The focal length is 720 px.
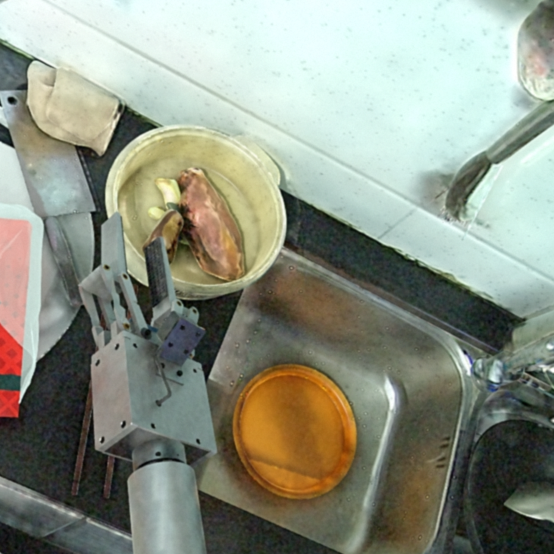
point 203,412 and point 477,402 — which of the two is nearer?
point 203,412

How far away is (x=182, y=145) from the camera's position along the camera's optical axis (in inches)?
34.87

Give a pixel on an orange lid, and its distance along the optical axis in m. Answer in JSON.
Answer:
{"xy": [302, 431], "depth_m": 1.068}

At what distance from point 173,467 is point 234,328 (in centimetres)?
61.7

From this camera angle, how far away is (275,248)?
0.853 m

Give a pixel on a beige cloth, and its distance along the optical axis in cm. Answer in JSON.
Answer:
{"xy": [92, 118], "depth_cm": 85.2}

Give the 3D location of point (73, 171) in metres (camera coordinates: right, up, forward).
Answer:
(-0.243, 0.126, 0.853)

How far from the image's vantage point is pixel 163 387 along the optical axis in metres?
0.520

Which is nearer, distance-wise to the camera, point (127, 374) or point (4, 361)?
point (127, 374)

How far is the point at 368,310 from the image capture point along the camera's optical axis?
1.028 metres

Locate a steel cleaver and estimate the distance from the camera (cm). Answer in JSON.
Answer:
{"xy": [58, 161], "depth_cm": 85.0}

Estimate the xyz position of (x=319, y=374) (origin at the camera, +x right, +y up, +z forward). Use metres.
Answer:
(0.065, -0.150, 1.098)

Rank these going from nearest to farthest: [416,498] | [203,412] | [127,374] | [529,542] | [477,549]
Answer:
[127,374], [203,412], [477,549], [416,498], [529,542]

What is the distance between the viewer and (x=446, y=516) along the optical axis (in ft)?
3.057

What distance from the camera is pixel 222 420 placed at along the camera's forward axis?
3.397ft

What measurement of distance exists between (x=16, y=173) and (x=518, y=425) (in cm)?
77.3

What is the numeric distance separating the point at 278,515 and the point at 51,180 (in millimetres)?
555

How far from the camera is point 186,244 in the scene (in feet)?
2.878

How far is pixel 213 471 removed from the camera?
1000mm

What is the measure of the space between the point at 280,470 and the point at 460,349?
0.311 m
